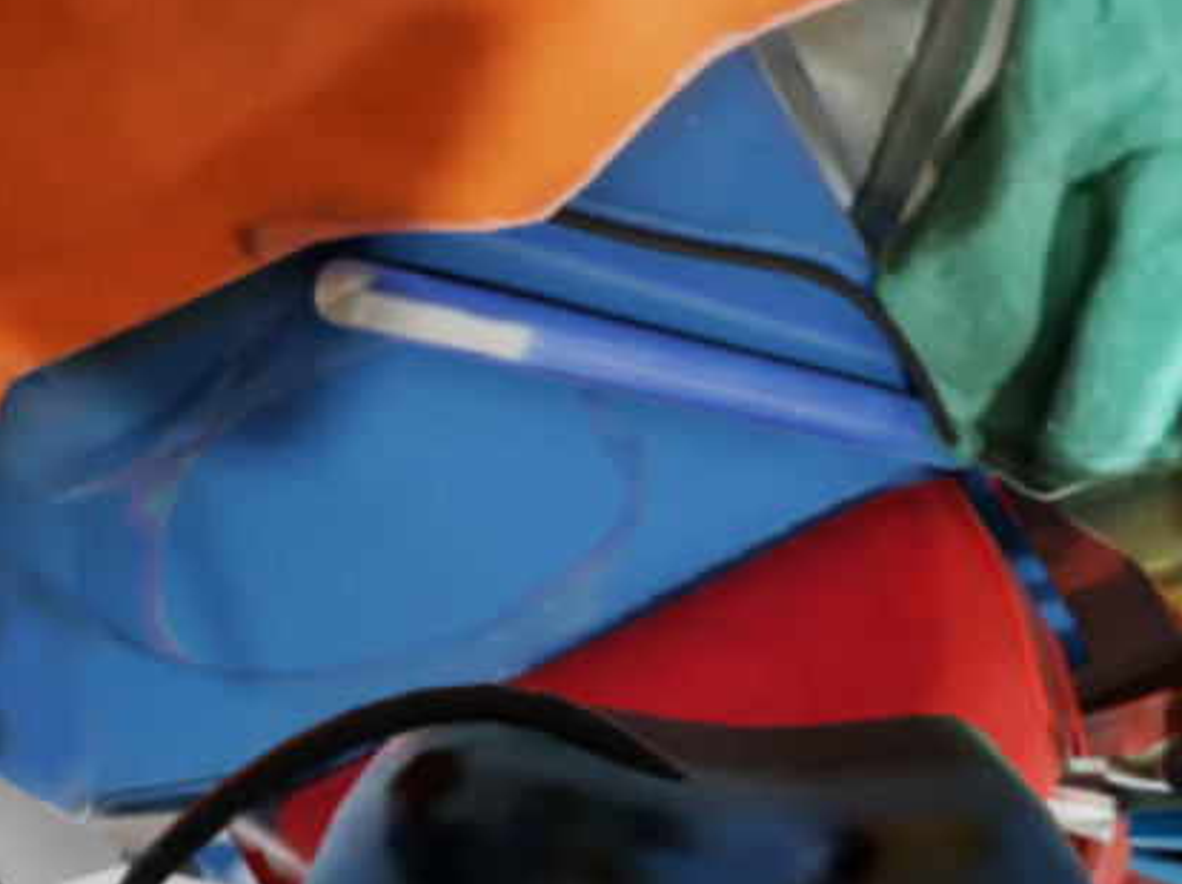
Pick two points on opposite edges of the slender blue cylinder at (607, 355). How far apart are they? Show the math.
Actual span ~ 13.2 cm
Opposite edges: (317, 283), (981, 449)
Apparent span = sqrt((981 - 317)**2 + (449 - 283)**2) = 684 px
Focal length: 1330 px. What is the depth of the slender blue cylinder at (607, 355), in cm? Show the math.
Distance from the camera = focal length * actual span / apparent span = 1330 * 13.2 / 684 = 25.7 cm
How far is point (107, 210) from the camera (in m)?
0.198
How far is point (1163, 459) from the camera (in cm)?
26.8
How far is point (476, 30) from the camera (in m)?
0.175
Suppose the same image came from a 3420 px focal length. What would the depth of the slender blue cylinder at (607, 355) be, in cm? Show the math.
Distance from the camera = focal length * actual span / apparent span = 3420 * 13.2 / 684 = 66.0 cm
